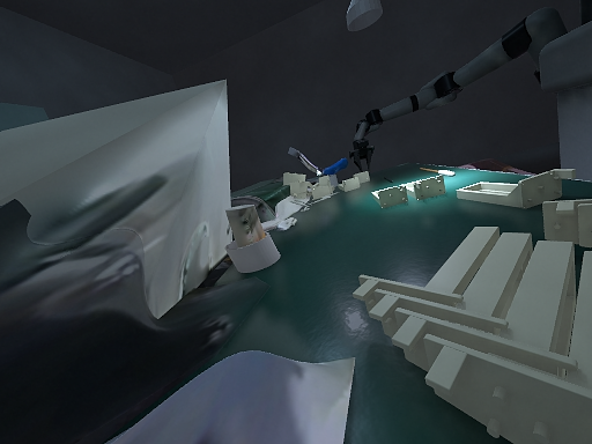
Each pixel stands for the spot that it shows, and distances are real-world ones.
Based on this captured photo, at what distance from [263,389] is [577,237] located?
0.298 meters

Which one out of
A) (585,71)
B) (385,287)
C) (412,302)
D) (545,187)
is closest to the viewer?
(412,302)

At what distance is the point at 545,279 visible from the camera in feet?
0.473

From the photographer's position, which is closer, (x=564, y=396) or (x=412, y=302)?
(x=564, y=396)

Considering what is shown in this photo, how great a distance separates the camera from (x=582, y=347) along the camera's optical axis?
10.2 centimetres

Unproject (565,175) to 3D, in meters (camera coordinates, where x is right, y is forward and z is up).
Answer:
(0.360, 0.325, 0.062)

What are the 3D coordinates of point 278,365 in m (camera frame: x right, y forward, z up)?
(-0.012, 0.161, -0.095)

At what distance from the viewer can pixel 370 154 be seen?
102.2 cm

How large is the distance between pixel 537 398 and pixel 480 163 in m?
1.604

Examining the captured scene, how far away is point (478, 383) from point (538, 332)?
0.122ft

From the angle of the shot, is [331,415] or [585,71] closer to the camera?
[331,415]

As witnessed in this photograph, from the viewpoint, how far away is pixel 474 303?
0.143 metres

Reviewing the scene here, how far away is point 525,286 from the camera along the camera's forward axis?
0.471 feet

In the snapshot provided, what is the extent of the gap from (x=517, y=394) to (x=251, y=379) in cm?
13.1

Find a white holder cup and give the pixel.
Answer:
(260,253)

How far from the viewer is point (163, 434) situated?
0.429 feet

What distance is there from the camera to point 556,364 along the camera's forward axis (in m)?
0.097

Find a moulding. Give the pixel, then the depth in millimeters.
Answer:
(534, 332), 115 millimeters

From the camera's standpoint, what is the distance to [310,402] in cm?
14.4
